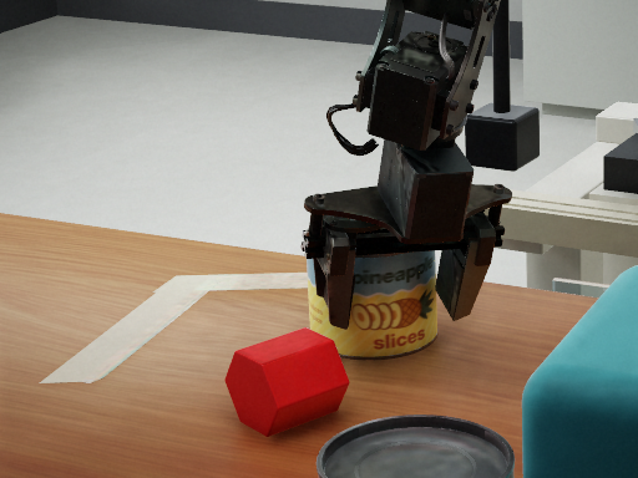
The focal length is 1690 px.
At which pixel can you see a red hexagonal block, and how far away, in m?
(297, 377), 0.763 m

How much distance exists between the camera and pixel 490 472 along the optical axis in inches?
21.92

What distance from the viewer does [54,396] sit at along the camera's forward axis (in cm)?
82.4

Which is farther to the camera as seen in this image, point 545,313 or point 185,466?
point 545,313

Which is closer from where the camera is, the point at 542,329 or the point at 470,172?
the point at 470,172

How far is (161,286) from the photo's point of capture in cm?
95.6

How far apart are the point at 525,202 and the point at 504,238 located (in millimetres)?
43

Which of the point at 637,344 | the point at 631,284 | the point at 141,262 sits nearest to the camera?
the point at 637,344

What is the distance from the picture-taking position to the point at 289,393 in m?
0.759

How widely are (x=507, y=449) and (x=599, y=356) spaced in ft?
0.255

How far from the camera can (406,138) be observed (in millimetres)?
744

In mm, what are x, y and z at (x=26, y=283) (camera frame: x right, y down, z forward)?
(-168, 25, 974)

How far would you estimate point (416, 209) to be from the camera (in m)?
0.761

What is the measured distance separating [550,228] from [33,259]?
310 mm

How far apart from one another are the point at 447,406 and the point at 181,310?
192 mm

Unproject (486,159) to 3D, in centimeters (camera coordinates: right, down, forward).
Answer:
(11.6, -5.5, 117.5)

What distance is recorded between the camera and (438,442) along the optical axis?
579 mm

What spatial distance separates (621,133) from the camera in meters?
1.206
